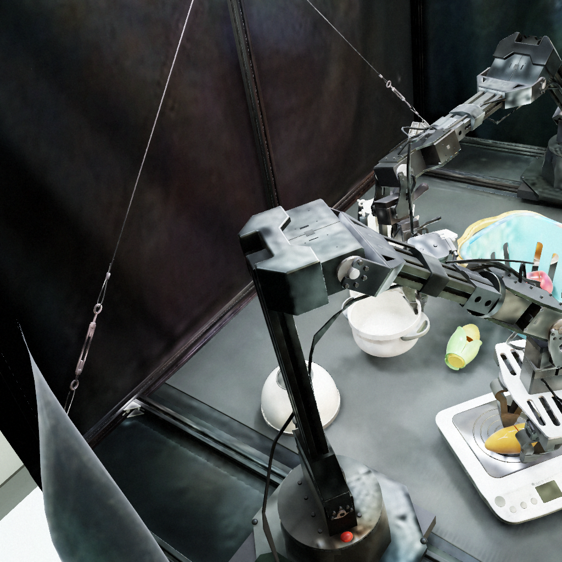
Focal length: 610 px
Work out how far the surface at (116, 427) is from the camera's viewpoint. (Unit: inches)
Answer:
Somewhere near 39.5 inches.
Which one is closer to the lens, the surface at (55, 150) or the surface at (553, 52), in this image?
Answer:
Pretty sure it's the surface at (55, 150).
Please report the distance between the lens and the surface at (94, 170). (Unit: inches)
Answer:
Close to 34.0 inches.
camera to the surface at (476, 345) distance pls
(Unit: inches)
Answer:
Roughly 37.9 inches from the viewpoint.
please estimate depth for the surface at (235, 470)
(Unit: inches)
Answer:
Around 35.4 inches.
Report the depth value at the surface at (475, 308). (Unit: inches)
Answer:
Looks like 23.2 inches.
